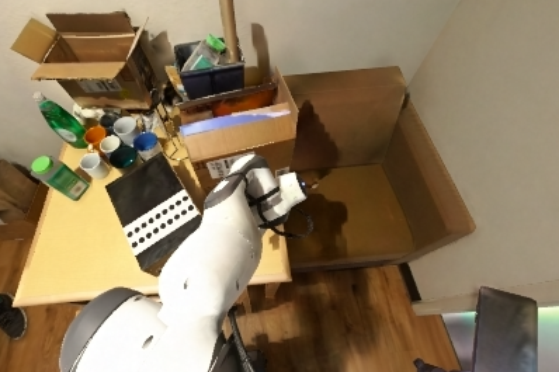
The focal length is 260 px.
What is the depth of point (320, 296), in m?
1.537
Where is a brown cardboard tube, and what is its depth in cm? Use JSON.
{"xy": [228, 16], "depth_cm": 80.0}
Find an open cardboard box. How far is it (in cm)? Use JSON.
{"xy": [91, 65], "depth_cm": 89.2}
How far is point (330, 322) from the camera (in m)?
1.473
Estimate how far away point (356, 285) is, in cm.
155.9
